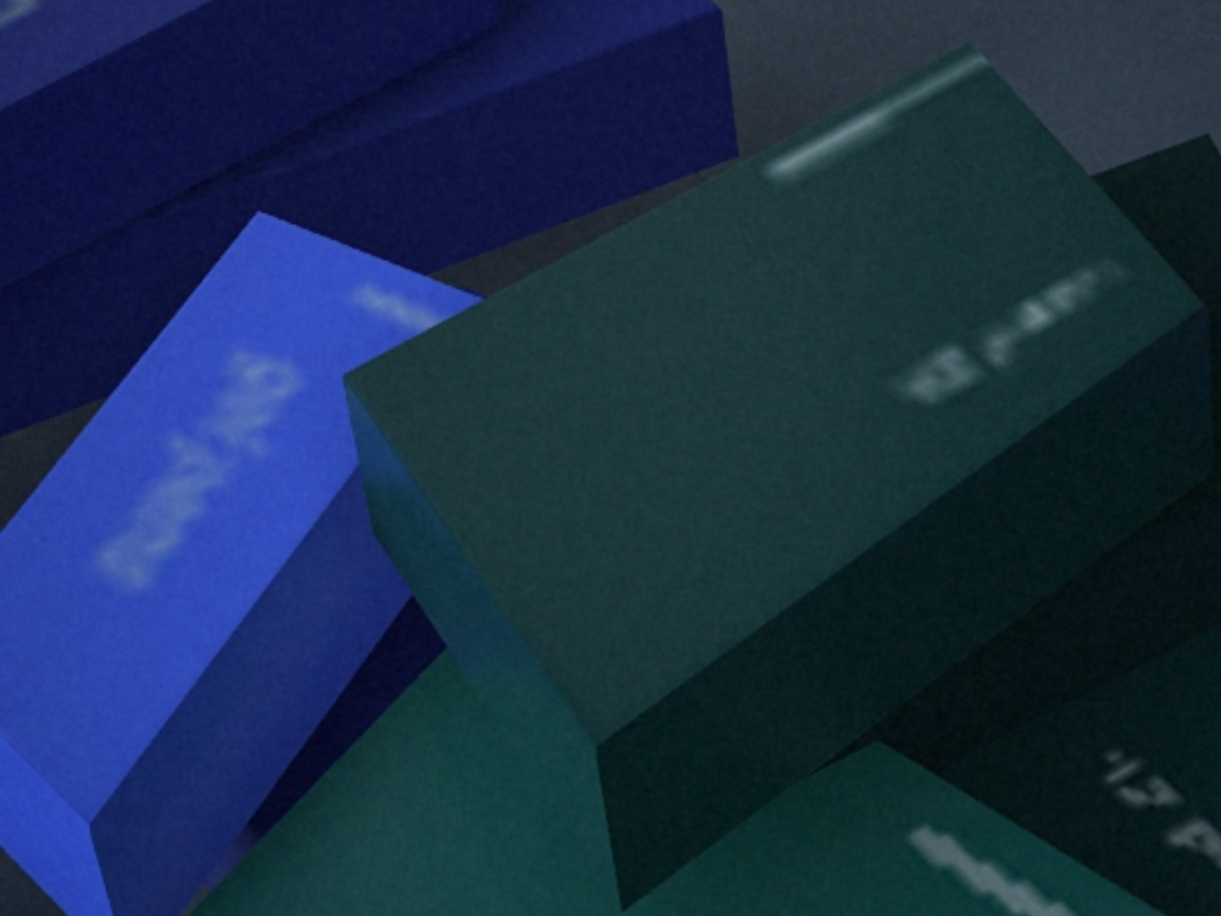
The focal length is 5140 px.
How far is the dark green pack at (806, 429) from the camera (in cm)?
58.2
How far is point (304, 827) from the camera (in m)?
0.582
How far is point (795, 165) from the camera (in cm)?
59.3
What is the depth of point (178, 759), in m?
0.571
